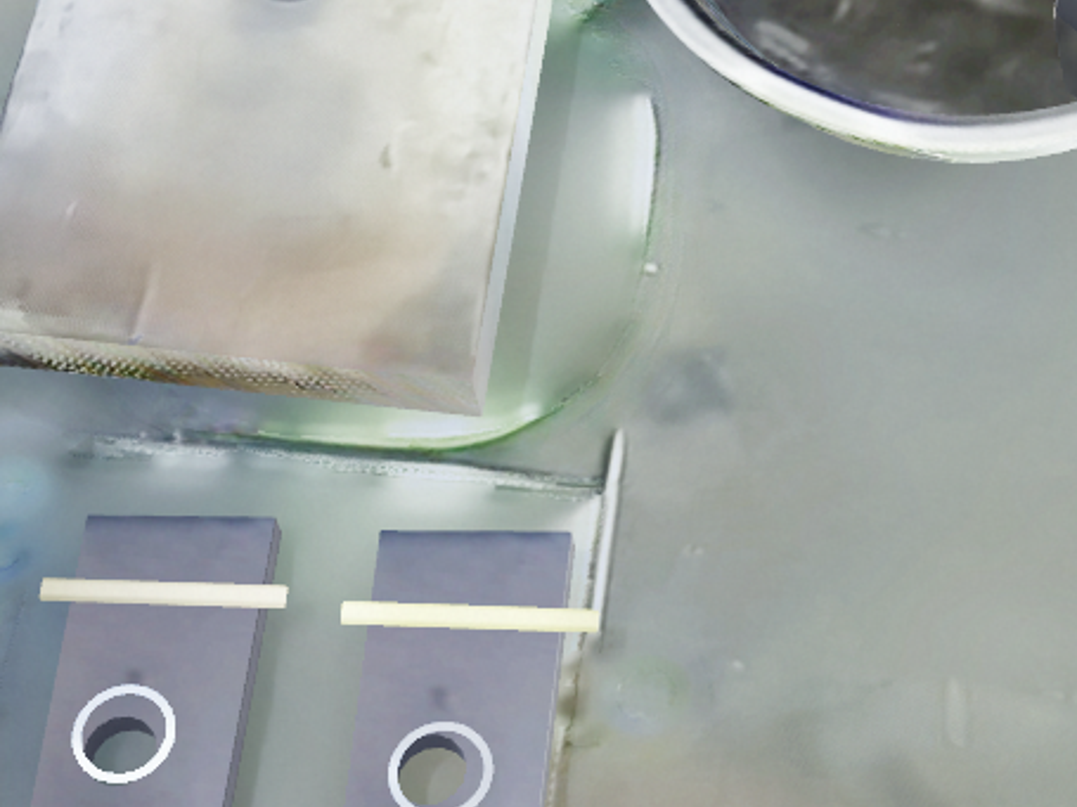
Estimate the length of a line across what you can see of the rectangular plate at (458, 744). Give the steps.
Actual size ≈ 5.1 cm
Opposite edges: (353, 732), (551, 755)
Size in pixels = √((551 - 353)² + (755 - 732)²) = 199 px
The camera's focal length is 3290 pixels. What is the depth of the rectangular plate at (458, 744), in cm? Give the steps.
Depth = focal length × actual size / size in pixels = 3290 × 5.1 / 199 = 84.3 cm
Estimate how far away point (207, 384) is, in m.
0.900
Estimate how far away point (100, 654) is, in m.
0.849
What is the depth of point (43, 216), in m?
0.913
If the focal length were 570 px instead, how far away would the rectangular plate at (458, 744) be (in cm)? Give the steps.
Depth = focal length × actual size / size in pixels = 570 × 5.1 / 199 = 14.6 cm
